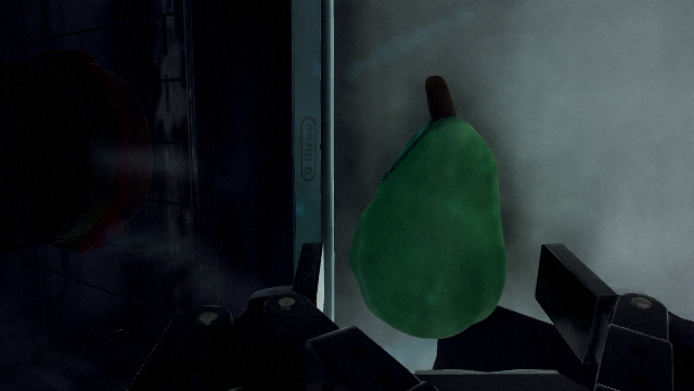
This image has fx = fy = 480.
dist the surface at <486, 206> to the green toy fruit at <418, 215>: 1 in
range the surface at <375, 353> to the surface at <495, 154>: 5 in
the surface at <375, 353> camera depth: 4 in
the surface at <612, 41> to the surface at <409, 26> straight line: 3 in
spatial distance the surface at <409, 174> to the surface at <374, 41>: 3 in
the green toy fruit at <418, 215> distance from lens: 6 in
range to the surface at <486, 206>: 7 in
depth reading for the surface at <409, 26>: 8 in
